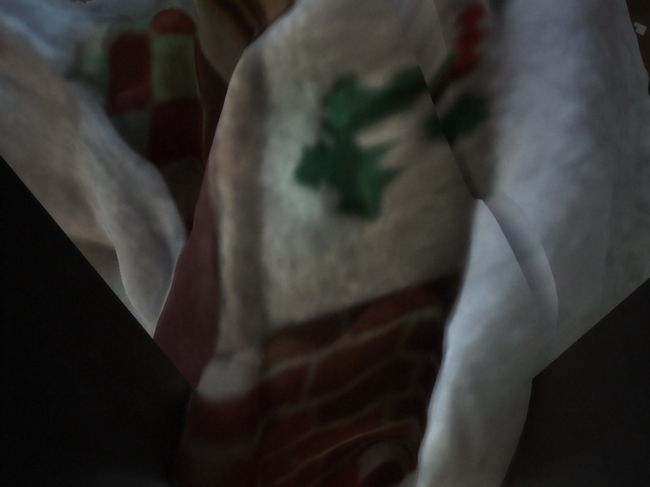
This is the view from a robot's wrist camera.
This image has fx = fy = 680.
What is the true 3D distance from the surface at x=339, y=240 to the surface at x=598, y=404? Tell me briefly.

3.6 centimeters or so.

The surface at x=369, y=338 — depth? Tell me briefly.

I'd estimate 9.0 centimeters.

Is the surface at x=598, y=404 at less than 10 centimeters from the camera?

yes

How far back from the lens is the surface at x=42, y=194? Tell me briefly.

Roughly 13.1 centimeters from the viewpoint.

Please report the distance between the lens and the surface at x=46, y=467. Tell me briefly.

About 4.7 centimeters.

